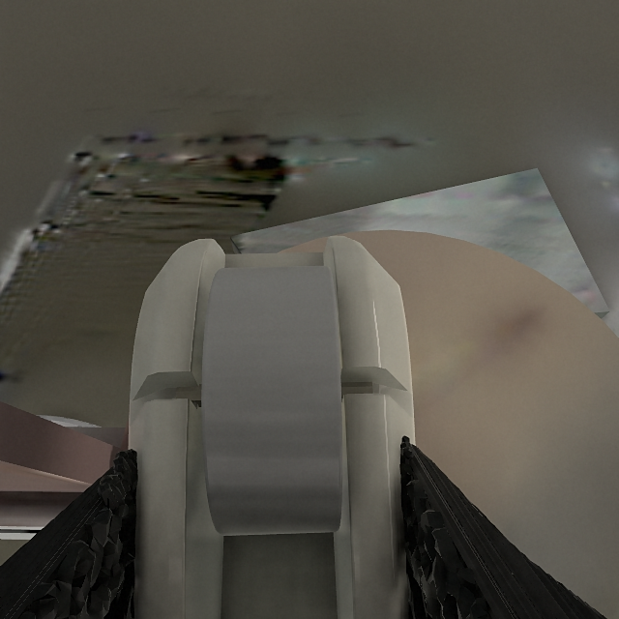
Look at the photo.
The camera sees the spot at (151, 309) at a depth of 9.5 cm.
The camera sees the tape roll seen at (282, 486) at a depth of 7.1 cm.
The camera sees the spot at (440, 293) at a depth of 18.2 cm.
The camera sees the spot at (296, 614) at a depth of 10.3 cm.
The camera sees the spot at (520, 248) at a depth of 34.2 cm.
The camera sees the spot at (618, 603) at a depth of 14.3 cm.
